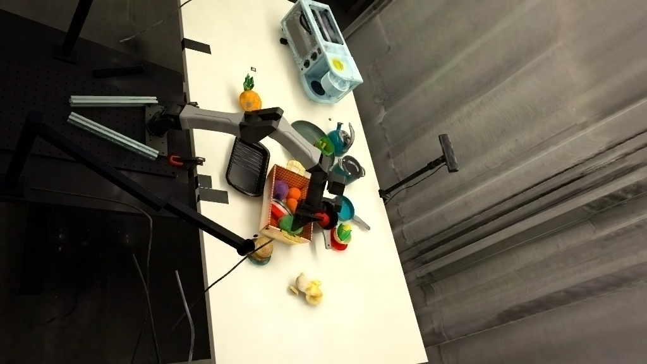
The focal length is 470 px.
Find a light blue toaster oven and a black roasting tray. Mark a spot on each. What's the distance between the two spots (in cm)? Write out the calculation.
Light blue toaster oven: at (304, 35), depth ≈ 215.4 cm
Black roasting tray: at (245, 168), depth ≈ 175.6 cm
Difference in the image plane ≈ 64.7 cm
Depth difference = 215.4 − 175.6 = 39.8 cm
Total distance = √(difference in the image plane² + depth difference²) = √(64.7² + 39.8²) = 76.0 cm
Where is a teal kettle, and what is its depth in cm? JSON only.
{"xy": [341, 147], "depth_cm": 208.7}
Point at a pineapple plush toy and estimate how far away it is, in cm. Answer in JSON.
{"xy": [247, 101], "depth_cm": 184.0}
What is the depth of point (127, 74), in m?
1.62
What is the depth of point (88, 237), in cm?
205.6
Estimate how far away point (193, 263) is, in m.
2.30
